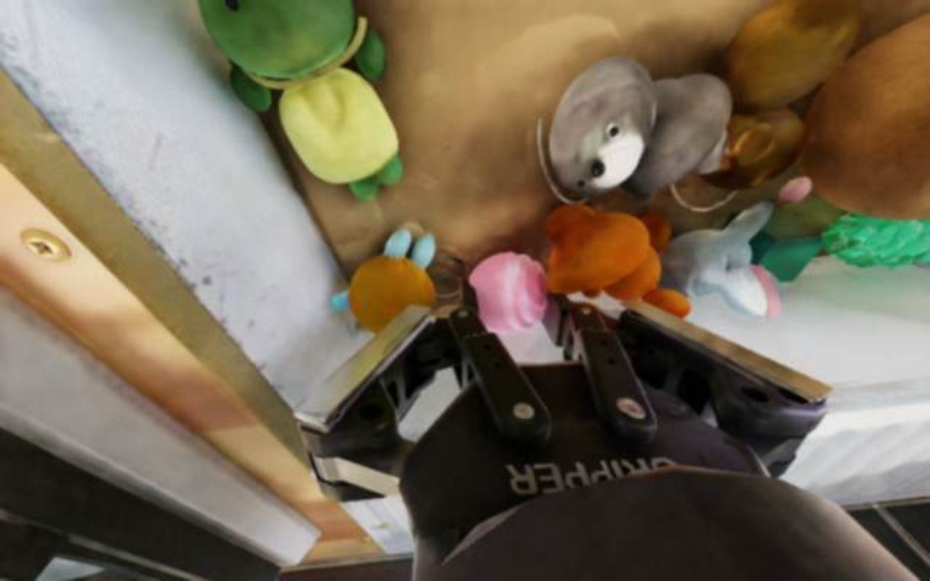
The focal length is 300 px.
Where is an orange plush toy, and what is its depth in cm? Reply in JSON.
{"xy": [612, 243], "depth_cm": 12.5}
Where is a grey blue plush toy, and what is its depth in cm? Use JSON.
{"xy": [715, 265], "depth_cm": 15.2}
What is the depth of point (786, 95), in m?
0.11
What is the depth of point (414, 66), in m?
0.11
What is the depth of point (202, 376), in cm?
8.3
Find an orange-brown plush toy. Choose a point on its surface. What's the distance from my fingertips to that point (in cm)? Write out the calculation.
Where the fingertips would meet: at (506, 290), depth ~ 17.1 cm
Orange-brown plush toy: at (400, 282), depth ~ 14.1 cm
Ahead = object depth - fingertip depth = 14.1 - 17.1 = -3.0 cm
Right of the fingertips ~ -5.2 cm
Down from the fingertips ~ -0.4 cm
Distance = sqrt(ahead**2 + right**2 + down**2) = sqrt((-3.0)**2 + (-5.2)**2 + (-0.4)**2) = 6.0 cm
